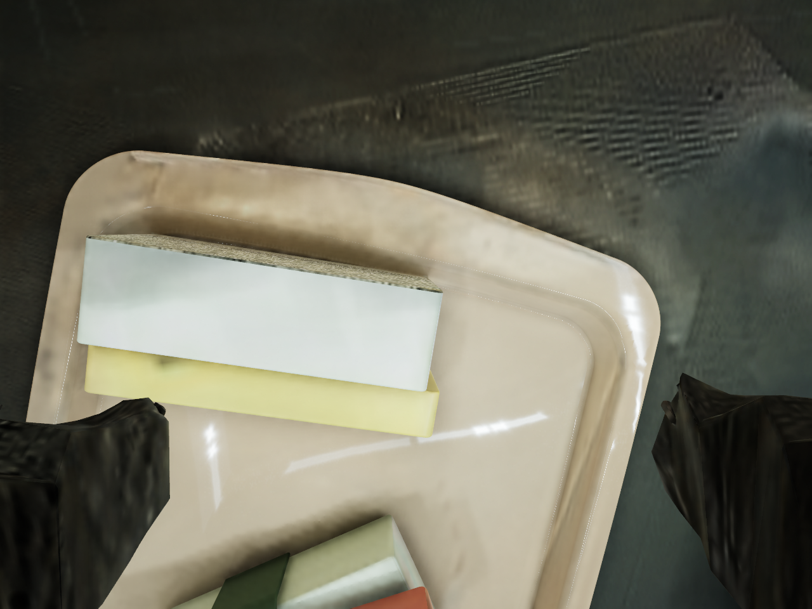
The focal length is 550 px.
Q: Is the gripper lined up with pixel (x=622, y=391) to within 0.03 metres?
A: no
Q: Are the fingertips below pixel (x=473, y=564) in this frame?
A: No.
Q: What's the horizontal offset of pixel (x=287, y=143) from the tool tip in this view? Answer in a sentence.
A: My estimate is 0.031 metres to the left.
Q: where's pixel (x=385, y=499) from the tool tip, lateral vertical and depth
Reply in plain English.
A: 0.006 metres to the left, 0.066 metres down and 0.064 metres forward from the fingertips.
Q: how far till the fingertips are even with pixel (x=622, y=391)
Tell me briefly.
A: Still 0.066 metres.
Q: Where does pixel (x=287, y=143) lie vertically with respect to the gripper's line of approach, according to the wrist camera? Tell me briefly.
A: 0.027 metres up in the tool frame.
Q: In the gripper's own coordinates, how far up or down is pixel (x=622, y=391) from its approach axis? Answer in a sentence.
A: The up/down move of the end effector in its own frame that lines it up with pixel (x=622, y=391) is 0.033 metres down.
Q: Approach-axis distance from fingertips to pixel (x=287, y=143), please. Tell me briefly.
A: 0.088 metres from the fingertips.
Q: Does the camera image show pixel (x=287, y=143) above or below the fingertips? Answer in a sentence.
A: Pixel (x=287, y=143) appears above the fingertips in the camera image.
